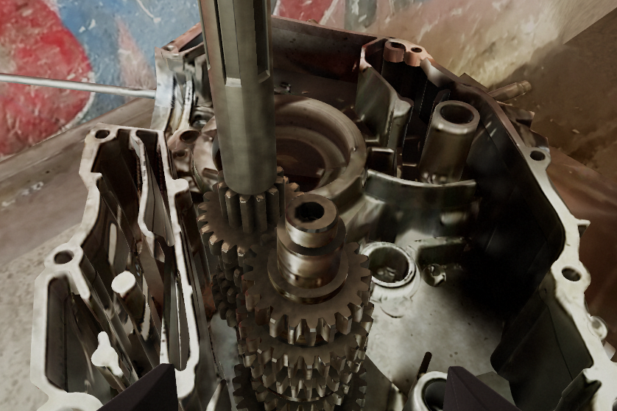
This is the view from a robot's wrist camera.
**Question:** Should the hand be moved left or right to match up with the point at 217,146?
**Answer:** The point at 217,146 lies to the gripper's left.

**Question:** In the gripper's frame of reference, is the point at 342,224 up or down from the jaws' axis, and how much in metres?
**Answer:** The up/down offset of the point at 342,224 from the tool axis, in the gripper frame, is 0.019 m up.

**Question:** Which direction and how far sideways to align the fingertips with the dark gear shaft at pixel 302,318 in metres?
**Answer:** The lateral shift required before the jaws line up with the dark gear shaft at pixel 302,318 is 0.003 m left.

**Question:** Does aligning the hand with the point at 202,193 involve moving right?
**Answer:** no

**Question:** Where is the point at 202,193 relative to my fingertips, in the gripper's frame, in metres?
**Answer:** In the gripper's own frame, the offset from the fingertips to the point at 202,193 is 0.063 m left, 0.021 m down and 0.175 m forward.

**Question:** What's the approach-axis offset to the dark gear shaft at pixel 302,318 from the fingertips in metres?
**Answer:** The forward offset of the dark gear shaft at pixel 302,318 from the gripper's fingertips along the gripper's axis is 0.038 m.

